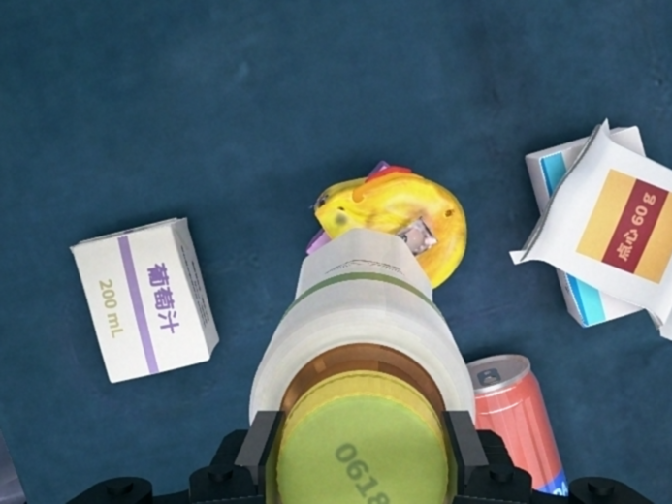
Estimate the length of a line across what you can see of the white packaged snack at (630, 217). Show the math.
True span: about 7.7 cm
Opposite edges: (596, 287), (658, 163)
Span in the image = sqrt((658 - 596)^2 + (287 - 163)^2) = 139 px
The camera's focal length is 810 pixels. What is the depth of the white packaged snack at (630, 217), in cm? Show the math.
Distance = focal length * true span / span in the image = 810 * 7.7 / 139 = 44.9 cm
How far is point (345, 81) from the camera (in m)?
0.51
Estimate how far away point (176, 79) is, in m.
0.51
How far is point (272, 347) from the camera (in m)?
0.22
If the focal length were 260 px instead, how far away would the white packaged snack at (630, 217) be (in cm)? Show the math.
Distance = focal length * true span / span in the image = 260 * 7.7 / 139 = 14.4 cm
